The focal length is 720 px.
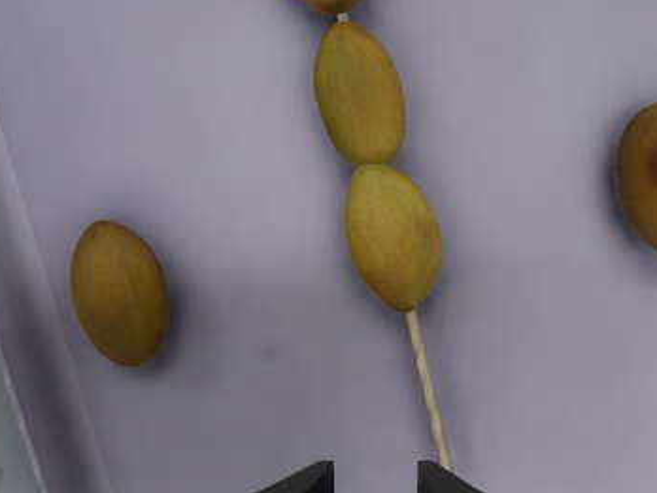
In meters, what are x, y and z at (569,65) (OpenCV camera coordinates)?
(0.062, -0.047, 0.180)

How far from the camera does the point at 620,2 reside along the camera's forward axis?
17.6 centimetres

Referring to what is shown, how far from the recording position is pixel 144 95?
0.628 feet

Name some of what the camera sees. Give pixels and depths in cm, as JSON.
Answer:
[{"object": "wooden skewer", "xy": [418, 350], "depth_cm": 18.8}, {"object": "olive", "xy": [104, 274], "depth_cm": 18.1}]

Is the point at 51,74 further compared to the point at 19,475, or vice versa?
the point at 19,475

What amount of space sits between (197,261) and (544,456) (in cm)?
11.2

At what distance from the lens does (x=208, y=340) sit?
8.05 inches

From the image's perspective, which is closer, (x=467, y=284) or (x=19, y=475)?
(x=467, y=284)

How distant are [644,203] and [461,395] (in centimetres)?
7.4

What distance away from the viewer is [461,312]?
0.20m

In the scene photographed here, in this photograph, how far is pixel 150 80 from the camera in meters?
0.19

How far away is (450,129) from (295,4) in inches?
2.00

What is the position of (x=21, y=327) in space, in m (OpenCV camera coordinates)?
(-0.082, 0.021, 0.203)

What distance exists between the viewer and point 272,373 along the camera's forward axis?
20.5cm

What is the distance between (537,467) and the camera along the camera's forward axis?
20.5cm

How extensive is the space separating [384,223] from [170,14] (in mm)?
77

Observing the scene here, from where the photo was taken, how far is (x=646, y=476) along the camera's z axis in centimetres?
20.3
